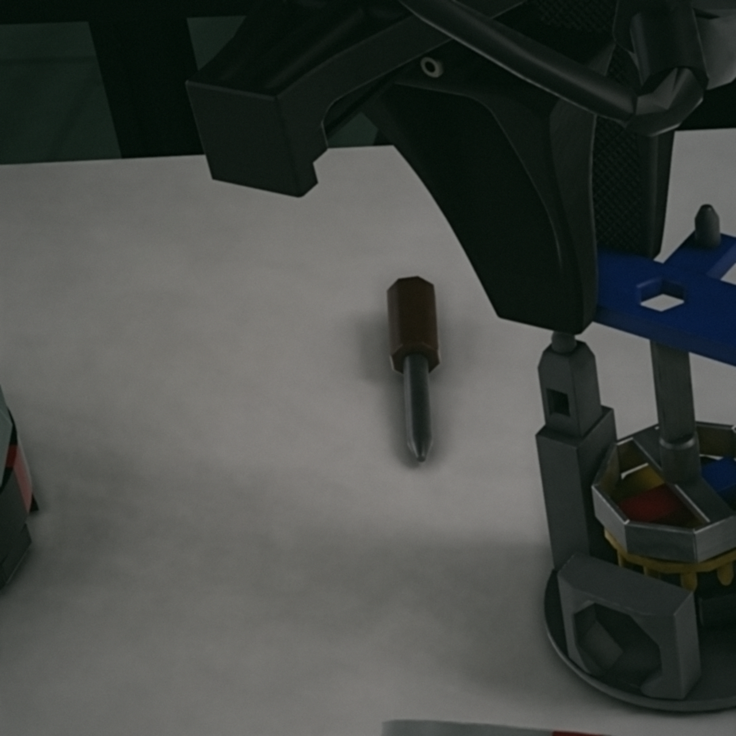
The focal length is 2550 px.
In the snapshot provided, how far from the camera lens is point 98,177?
0.73m

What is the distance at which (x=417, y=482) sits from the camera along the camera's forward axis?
60.2 cm

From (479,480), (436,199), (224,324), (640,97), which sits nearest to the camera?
(640,97)

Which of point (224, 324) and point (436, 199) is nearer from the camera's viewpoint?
point (436, 199)

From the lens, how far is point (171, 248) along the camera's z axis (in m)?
0.70

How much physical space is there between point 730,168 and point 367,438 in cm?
13.9

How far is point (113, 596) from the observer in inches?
23.06

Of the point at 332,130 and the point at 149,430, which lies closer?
the point at 332,130

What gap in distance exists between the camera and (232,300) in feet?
2.21

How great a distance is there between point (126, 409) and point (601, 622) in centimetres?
15.1

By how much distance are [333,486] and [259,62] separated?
7.86 inches

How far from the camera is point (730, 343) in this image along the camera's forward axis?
19.22 inches

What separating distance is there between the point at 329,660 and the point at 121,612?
0.05 metres

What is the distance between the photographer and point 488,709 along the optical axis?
21.22 inches

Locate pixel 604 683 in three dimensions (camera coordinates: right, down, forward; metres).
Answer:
(0.049, 0.066, 0.534)

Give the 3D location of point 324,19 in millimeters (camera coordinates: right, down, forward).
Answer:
(-7, -59, 430)

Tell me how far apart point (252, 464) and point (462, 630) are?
82 millimetres

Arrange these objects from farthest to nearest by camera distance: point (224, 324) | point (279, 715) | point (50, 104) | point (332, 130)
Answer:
point (50, 104), point (224, 324), point (279, 715), point (332, 130)

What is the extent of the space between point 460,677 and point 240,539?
0.240 ft

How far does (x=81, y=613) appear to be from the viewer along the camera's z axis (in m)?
0.58

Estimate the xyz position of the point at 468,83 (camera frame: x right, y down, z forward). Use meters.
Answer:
(0.018, -0.050, 0.451)

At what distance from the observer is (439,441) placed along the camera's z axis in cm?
61.3

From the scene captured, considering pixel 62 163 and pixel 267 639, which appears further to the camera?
pixel 62 163
